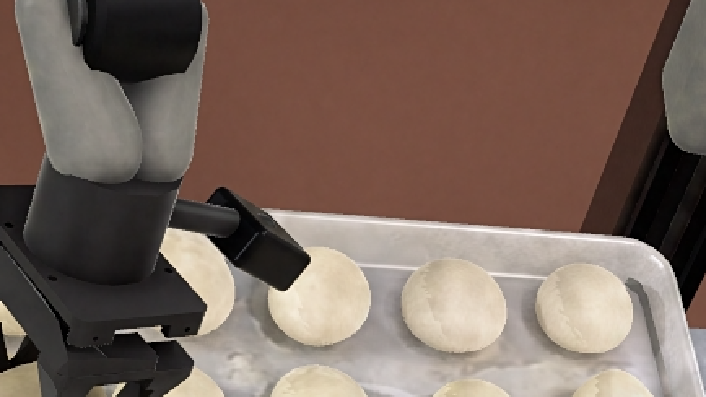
the tray dough ball located at column 435, row 293 grip opening (cm) ... 6
the tray dough ball located at column 435, row 293 camera depth (cm) ... 94
